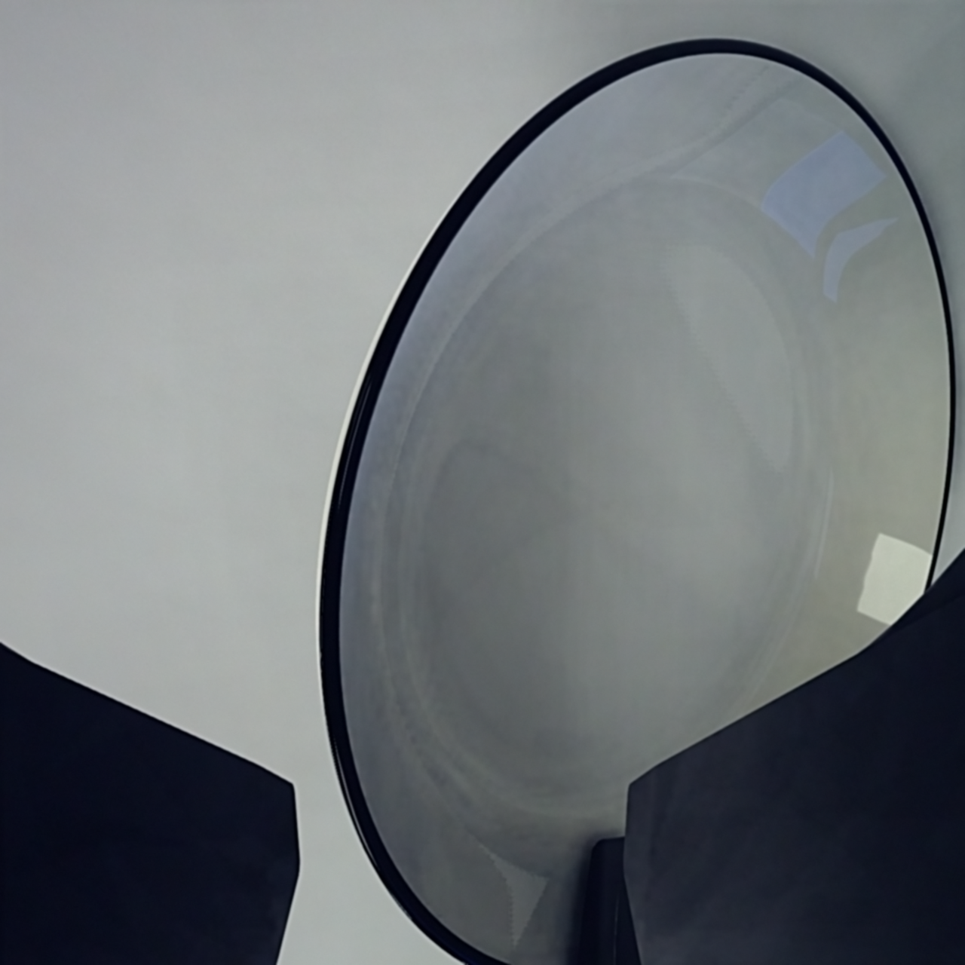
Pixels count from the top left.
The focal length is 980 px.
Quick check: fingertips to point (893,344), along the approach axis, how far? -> 0.144 m
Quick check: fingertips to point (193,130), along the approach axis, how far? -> 0.189 m
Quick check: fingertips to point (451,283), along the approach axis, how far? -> 0.070 m
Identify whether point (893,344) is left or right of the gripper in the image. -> right
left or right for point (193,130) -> left
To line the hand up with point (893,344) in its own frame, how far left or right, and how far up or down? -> right: 0.102 m, up: 0.024 m
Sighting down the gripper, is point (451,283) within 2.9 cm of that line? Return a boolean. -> false
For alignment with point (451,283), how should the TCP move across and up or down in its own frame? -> left: 0.003 m, up: 0.049 m
